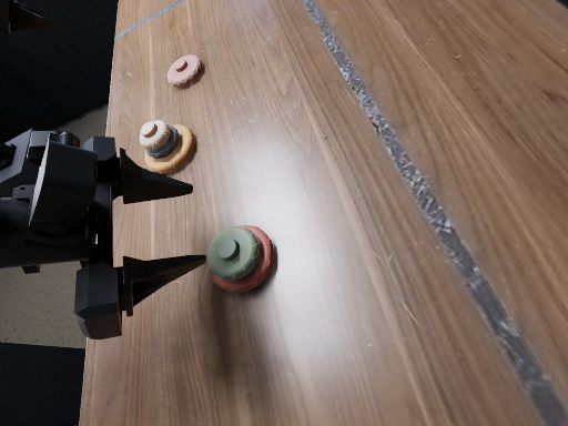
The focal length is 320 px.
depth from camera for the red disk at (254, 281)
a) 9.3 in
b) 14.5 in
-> b) 14.5 in
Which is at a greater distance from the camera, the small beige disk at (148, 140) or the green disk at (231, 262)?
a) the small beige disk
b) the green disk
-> a) the small beige disk
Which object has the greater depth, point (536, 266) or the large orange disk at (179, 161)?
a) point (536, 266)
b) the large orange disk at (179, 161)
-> b) the large orange disk at (179, 161)
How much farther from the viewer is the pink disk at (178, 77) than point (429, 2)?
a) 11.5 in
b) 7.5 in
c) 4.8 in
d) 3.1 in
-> c) 4.8 in
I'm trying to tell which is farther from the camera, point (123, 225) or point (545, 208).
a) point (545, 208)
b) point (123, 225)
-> b) point (123, 225)
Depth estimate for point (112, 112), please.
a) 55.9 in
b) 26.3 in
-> b) 26.3 in
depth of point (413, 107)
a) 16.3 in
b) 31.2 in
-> a) 16.3 in
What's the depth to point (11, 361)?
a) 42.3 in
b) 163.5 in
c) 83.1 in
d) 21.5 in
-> d) 21.5 in
